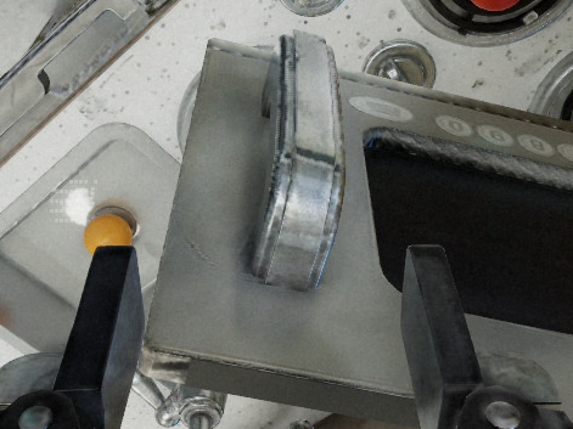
Query: Tell me the distance from the viewpoint to pixel x=282, y=315.
Result: Roughly 19.5 cm.
Query: What's the depth to pixel x=44, y=105?
Result: Depth: 66.4 cm.
Query: Am I right that pixel x=297, y=135 is closer to the camera than pixel x=486, y=214, or not? True or false?
Result: true
Query: Guess how far pixel x=381, y=140 is from the lens.
Result: I'd say 29.3 cm.
Query: how far away is pixel x=21, y=107 from the camera in this shot
Result: Its depth is about 73.9 cm.
Query: what is distance of pixel x=100, y=33 to the camera
Result: 75.6 cm from the camera.
